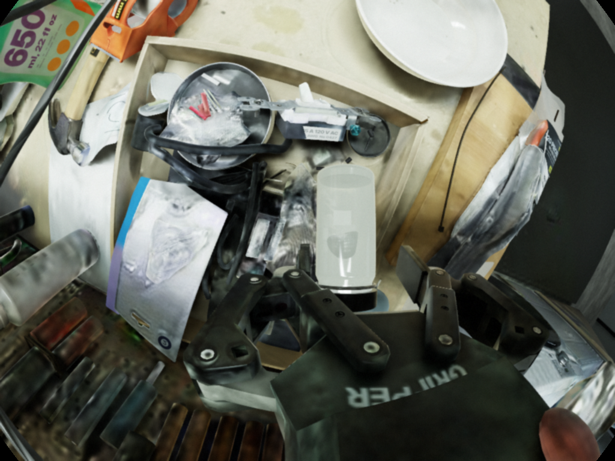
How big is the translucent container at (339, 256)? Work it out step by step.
Physical size ≈ 9.0 cm
Opposite edges: (345, 164), (345, 292)
Size in the image = 292 - 164 = 128 px
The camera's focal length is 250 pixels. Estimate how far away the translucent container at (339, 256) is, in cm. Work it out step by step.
Depth = focal length · physical size / size in the image = 250 · 9.0 / 128 = 17.6 cm
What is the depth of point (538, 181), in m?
0.166
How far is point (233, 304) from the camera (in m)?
0.093
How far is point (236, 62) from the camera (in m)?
0.166
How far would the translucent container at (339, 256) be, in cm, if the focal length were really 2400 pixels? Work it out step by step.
Depth = focal length · physical size / size in the image = 2400 · 9.0 / 128 = 168.8 cm
